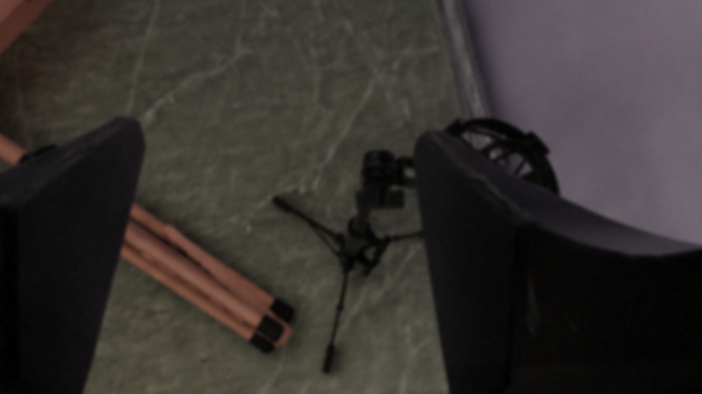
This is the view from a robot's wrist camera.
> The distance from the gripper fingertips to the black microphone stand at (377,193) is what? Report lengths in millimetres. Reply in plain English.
Straight-line range from the fingertips to the black microphone stand at (377,193): 211 millimetres.
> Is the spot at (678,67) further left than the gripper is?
No
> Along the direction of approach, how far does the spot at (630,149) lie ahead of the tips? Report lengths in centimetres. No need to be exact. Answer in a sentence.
Along the gripper's pointing direction, the spot at (630,149) lies ahead of the fingertips by 18 centimetres.
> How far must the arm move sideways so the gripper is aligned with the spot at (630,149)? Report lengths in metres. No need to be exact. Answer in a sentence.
Lining my fingers up with the spot at (630,149) takes a sideways move of 0.27 metres right.
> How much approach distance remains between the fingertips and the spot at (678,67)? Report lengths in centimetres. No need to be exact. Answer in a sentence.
Ignoring sideways offset, the spot at (678,67) is ahead of the fingertips along the tool axis by 19 centimetres.
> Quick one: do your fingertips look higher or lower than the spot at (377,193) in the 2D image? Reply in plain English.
The fingertips are higher in the 2D image.
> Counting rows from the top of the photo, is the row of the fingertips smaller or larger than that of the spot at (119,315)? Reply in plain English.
The row number is smaller for the fingertips.
